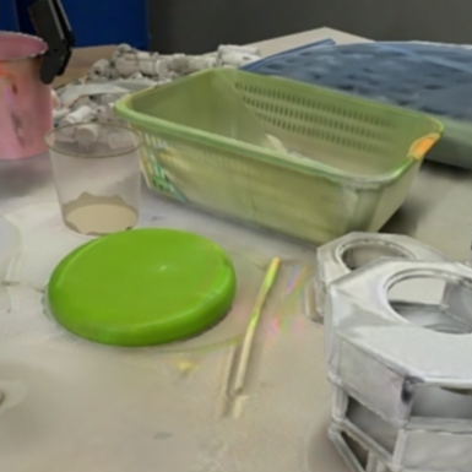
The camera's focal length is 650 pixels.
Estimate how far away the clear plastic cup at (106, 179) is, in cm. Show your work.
Real span: about 7.3 cm
Edge pixels: (53, 179), (140, 179)
Span in pixels = 140 - 53 = 87 px
Depth = focal length * real span / span in pixels = 650 * 7.3 / 87 = 54.5 cm
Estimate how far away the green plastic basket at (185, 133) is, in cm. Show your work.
Real span: about 28.3 cm
Edge pixels: (117, 117), (408, 189)
Span in pixels = sqrt((408 - 117)^2 + (189 - 117)^2) = 300 px
Depth = focal length * real span / span in pixels = 650 * 28.3 / 300 = 61.3 cm
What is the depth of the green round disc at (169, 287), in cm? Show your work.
Real span: about 14.2 cm
Edge pixels: (48, 287), (236, 287)
Span in pixels = 236 - 48 = 188 px
Depth = focal length * real span / span in pixels = 650 * 14.2 / 188 = 49.1 cm
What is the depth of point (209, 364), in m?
0.461
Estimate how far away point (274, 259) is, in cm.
57.6
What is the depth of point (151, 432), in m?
0.403
